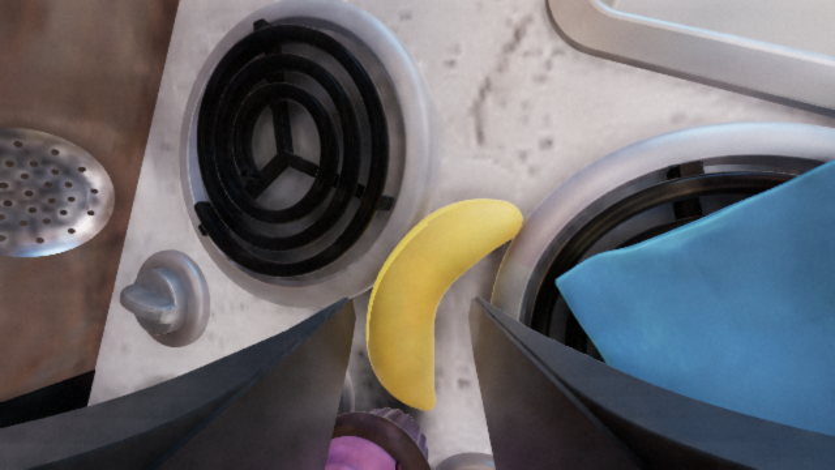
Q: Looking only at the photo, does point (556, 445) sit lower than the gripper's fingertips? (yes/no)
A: Yes
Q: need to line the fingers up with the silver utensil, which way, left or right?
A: left
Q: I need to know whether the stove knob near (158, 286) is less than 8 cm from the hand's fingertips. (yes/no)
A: No
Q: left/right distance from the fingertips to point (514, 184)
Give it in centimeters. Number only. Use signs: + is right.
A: 3.8
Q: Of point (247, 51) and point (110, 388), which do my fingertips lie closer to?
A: point (247, 51)
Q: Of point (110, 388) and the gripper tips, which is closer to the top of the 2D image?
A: The gripper tips
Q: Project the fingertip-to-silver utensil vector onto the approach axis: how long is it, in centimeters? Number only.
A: 6.7
